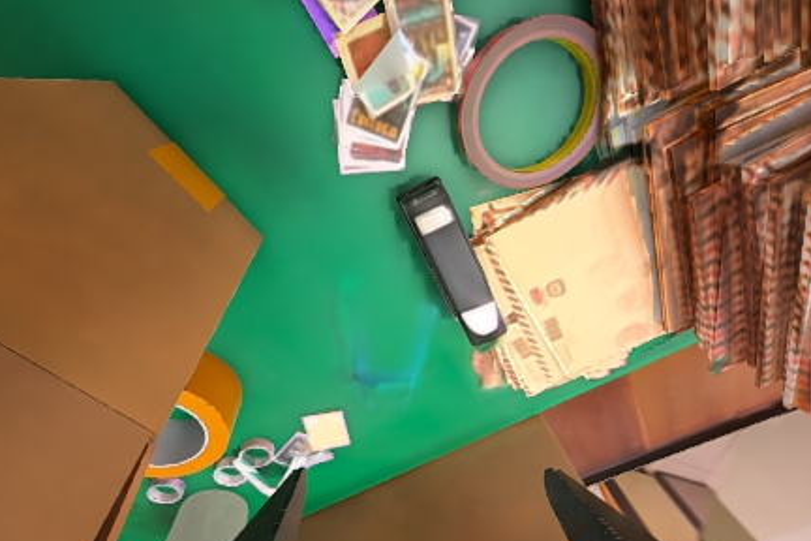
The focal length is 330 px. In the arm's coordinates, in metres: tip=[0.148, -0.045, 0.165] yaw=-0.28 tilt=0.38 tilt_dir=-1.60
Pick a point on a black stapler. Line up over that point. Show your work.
Black stapler: pixel (474, 295)
Going straight down, the gripper lands at: (369, 213)
Gap right in the picture ≈ 0.066 m
Gap up in the picture ≈ -0.044 m
Picture right, in the arm's axes = (cos(yaw), sin(yaw)) = (cos(-0.28), sin(-0.28)) = (0.961, -0.276)
Picture up, in the arm's axes = (-sin(yaw), cos(yaw)) = (0.276, 0.961)
Move = gap right · picture right + gap up · picture up = 0.066 · (0.961, -0.276) + (-0.044) · (0.276, 0.961) = (0.051, -0.060) m
Goal = tip + move = (0.148, -0.045) + (0.051, -0.060) = (0.199, -0.105) m
Length of the move = √(0.051² + (-0.060)²) = 0.079 m
Lined up to begin with (within 0.02 m)? 0.079 ≥ 0.02, so no
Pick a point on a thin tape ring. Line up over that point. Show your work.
Thin tape ring: pixel (596, 62)
Going straight down, the gripper lands at: (369, 213)
Gap right in the picture ≈ 0.134 m
Gap up in the picture ≈ 0.095 m
Picture right, in the arm's axes = (cos(yaw), sin(yaw)) = (cos(-0.28), sin(-0.28)) = (0.961, -0.276)
Picture up, in the arm's axes = (-sin(yaw), cos(yaw)) = (0.276, 0.961)
Move = gap right · picture right + gap up · picture up = 0.134 · (0.961, -0.276) + 0.095 · (0.276, 0.961) = (0.155, 0.054) m
Goal = tip + move = (0.148, -0.045) + (0.155, 0.054) = (0.303, 0.009) m
Length of the move = √(0.155² + 0.054²) = 0.164 m
Lined up to begin with (within 0.02 m)? 0.164 ≥ 0.02, so no
